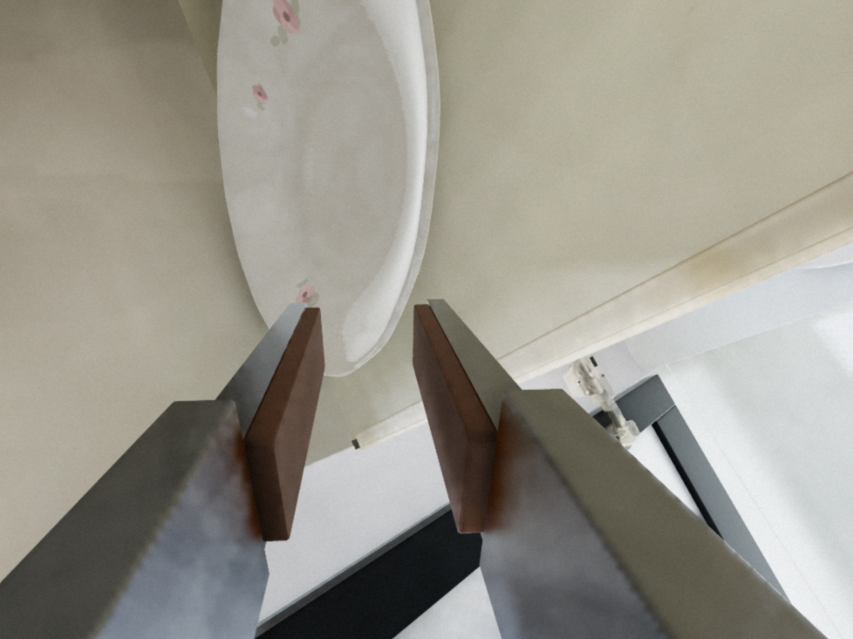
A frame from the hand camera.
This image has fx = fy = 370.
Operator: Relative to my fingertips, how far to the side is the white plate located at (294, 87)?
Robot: 36 millimetres to the left or so.
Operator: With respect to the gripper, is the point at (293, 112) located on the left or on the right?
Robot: Confirmed: left.
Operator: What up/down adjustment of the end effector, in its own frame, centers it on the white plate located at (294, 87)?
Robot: Target offset 77 millimetres up.
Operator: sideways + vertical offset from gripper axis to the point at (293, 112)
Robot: The in-plane displacement from the gripper axis to the point at (293, 112) amounts to 38 millimetres to the left and 66 millimetres up.
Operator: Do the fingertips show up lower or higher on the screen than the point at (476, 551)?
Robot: In the image, the fingertips appear higher than the point at (476, 551).
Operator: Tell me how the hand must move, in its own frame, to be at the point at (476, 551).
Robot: Head 69 millimetres to the right, 185 millimetres down and 84 millimetres forward.
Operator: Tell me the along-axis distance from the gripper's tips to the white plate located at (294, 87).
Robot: About 150 millimetres along the axis.
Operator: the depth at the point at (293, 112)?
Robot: It's 198 millimetres away.
